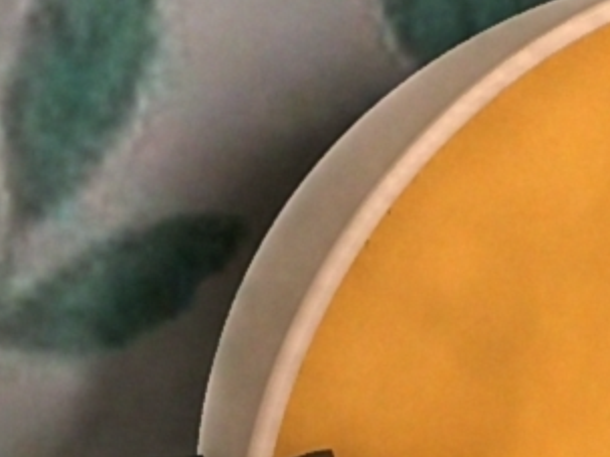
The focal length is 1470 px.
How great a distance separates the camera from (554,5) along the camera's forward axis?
0.511 feet

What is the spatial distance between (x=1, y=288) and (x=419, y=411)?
0.058 m

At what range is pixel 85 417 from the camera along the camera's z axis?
19.4cm

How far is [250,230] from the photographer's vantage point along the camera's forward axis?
200 millimetres

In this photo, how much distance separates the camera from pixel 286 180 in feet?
0.659

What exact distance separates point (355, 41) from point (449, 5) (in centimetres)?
1.5

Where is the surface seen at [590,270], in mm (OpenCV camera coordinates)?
(32, 5, 169)

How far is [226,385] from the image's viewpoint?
14.9 cm

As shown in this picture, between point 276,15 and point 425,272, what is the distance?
52mm

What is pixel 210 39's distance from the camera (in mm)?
192

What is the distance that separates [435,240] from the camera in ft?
0.525

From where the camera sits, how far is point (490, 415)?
0.167 meters

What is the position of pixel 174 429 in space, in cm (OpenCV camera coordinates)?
(-1.8, 2.8, 20.0)

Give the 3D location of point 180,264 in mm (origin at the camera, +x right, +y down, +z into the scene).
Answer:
(-17, 5, 196)

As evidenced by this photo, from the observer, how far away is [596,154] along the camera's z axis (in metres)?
0.164

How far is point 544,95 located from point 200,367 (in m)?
0.066

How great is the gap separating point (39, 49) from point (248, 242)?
0.040m
